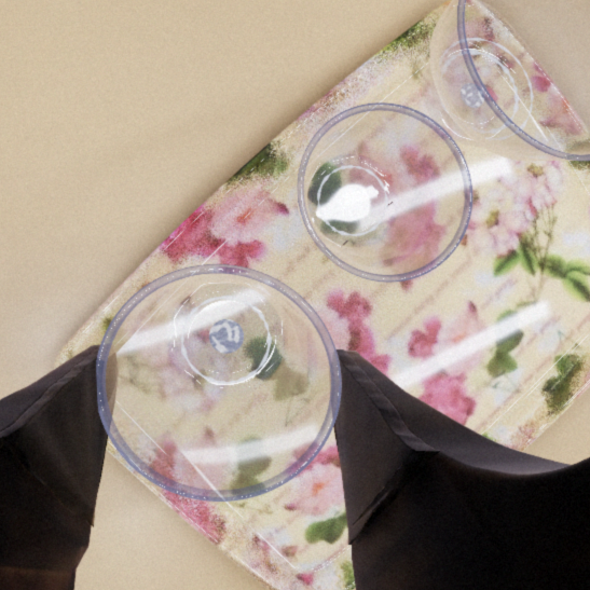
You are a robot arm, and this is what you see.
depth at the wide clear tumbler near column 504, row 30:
22.0 centimeters.
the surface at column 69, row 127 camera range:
23.8 centimeters.
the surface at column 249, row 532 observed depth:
26.7 centimeters.
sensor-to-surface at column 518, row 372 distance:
27.1 centimeters.
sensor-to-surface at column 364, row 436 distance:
10.8 centimeters.
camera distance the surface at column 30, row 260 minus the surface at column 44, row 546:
15.7 centimeters.
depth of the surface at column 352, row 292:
25.5 centimeters.
